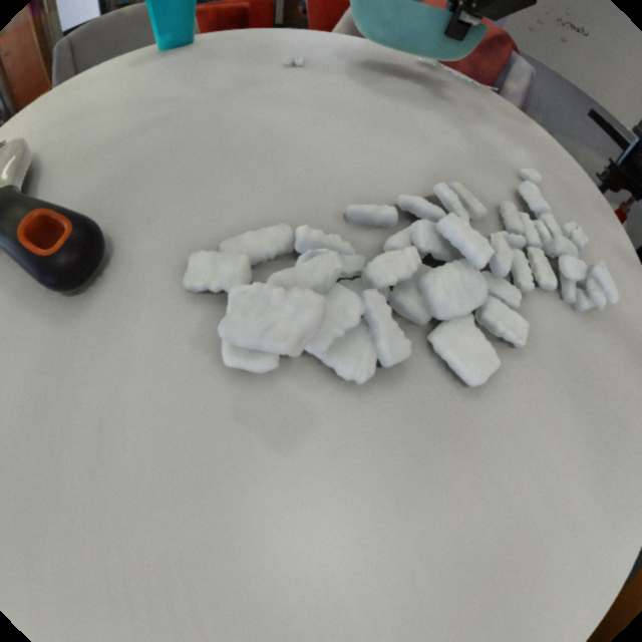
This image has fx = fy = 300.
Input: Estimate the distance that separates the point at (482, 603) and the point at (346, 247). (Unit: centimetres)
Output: 15.2 cm.
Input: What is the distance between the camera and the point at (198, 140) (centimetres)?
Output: 15.6 cm.
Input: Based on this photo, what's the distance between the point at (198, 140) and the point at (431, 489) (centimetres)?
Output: 22.0 cm.
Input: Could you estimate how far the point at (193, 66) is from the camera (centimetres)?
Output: 23.8 cm.
